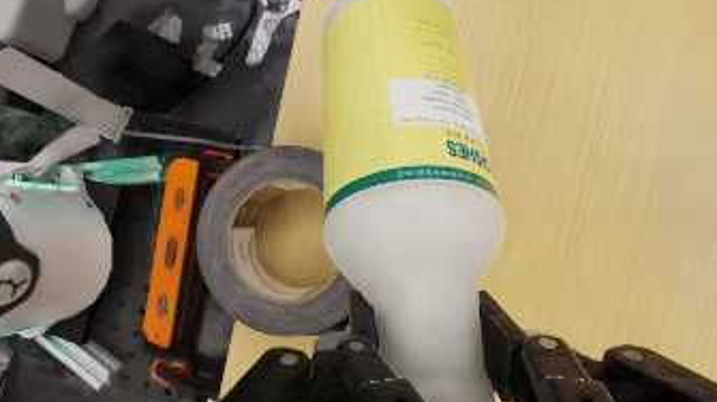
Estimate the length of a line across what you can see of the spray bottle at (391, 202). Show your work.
True span ≈ 6.1 cm
Endpoints: (325, 203), (498, 201)
Span in the image = √((498 − 325)² + (203 − 201)²) = 173 px
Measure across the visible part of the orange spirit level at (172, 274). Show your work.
True span ≈ 19.3 cm
Endpoints: (161, 346), (192, 160)
Span in the image = √((192 − 161)² + (346 − 160)²) = 189 px
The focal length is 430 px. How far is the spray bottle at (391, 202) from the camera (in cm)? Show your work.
Distance = focal length × true span / span in the image = 430 × 6.1 / 173 = 15.2 cm
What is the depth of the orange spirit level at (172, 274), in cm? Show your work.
Distance = focal length × true span / span in the image = 430 × 19.3 / 189 = 43.9 cm
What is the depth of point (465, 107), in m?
0.167
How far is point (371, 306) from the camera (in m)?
0.148
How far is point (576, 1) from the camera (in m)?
0.305
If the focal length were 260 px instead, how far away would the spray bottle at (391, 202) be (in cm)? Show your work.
Distance = focal length × true span / span in the image = 260 × 6.1 / 173 = 9.2 cm
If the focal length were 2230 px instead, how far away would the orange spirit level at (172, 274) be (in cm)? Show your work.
Distance = focal length × true span / span in the image = 2230 × 19.3 / 189 = 227.7 cm
